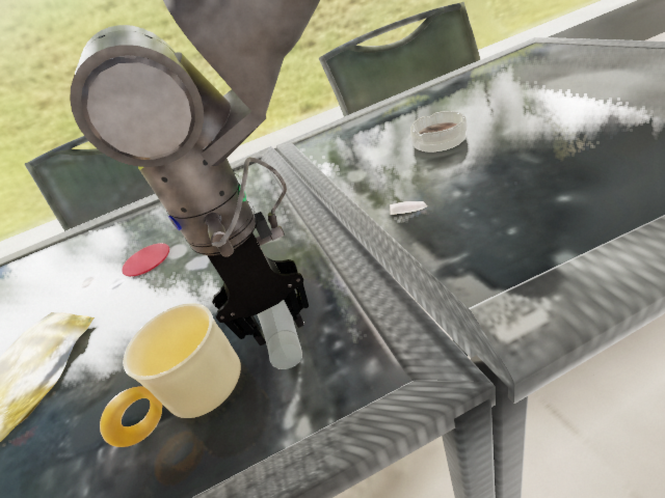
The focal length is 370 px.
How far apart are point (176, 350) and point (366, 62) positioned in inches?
39.43

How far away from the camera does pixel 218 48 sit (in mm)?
198

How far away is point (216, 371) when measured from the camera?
373mm

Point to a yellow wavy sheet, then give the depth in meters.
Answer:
[43,339], 0.551 meters

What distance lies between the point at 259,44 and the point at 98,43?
0.090 meters

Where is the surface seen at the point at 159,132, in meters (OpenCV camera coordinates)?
(-0.101, -0.068, 0.218)

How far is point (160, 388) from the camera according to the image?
35.0cm

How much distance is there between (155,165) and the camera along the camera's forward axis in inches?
9.07

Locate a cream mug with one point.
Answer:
[169,342]

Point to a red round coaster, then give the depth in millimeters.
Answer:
(150, 253), 691 millimeters

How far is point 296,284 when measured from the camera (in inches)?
14.57

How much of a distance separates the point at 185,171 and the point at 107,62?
0.072 metres

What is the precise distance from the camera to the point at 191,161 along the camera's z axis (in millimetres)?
243

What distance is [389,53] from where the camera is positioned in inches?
44.85

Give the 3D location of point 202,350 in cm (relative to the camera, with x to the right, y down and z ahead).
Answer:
(-12.3, 9.6, 35.3)

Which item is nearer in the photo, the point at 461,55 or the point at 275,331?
the point at 275,331

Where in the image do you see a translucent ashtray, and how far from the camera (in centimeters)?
(446, 135), 67.2 centimeters

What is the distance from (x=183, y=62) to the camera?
0.226 metres

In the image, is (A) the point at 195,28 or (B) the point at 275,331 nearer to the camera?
(A) the point at 195,28

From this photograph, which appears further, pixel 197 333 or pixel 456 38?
pixel 456 38

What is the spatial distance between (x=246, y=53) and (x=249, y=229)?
133mm
